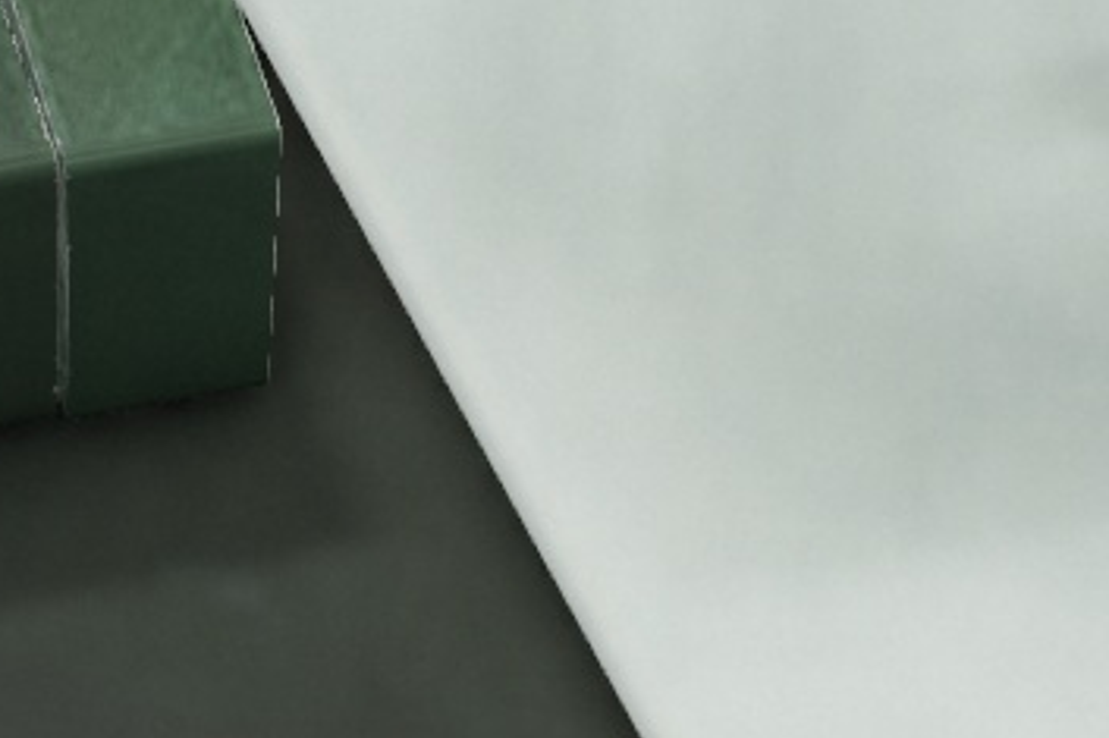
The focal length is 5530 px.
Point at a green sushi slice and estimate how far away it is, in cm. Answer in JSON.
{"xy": [199, 158], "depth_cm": 51.7}
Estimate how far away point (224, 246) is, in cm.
52.7
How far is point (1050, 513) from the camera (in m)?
0.53
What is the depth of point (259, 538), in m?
0.53
